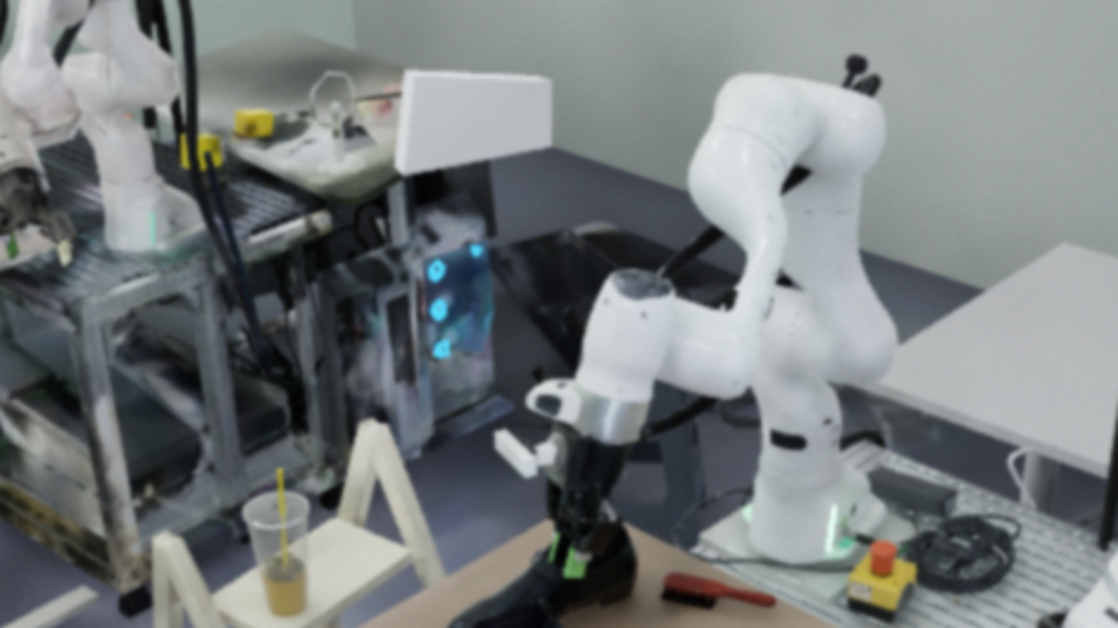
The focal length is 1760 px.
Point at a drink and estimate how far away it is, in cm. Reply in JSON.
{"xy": [286, 579], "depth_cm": 259.4}
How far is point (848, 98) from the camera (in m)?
2.156
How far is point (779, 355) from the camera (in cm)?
241.2
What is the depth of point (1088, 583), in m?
2.563
